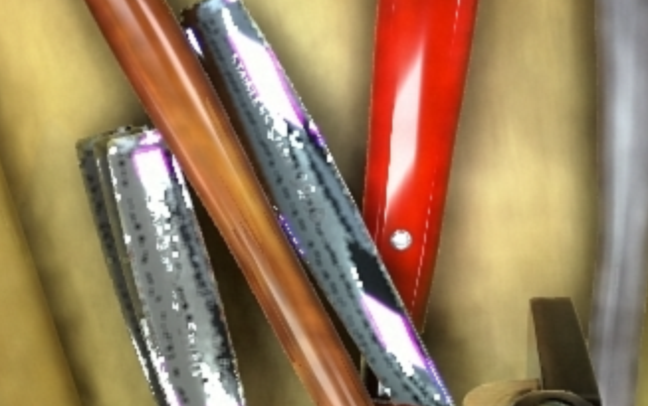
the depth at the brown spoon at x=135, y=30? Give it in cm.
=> Around 16.9 centimetres.
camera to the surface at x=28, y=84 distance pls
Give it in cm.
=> About 18.6 centimetres.
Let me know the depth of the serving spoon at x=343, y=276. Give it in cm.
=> Roughly 17.7 centimetres from the viewpoint.
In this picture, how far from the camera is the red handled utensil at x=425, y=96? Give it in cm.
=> 16.9 centimetres.
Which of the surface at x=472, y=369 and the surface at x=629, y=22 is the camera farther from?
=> The surface at x=472, y=369 is farther.
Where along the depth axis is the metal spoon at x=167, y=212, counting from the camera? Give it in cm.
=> That's 17.7 centimetres.
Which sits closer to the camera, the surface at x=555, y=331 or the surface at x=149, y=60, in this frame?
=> Looks like the surface at x=555, y=331.
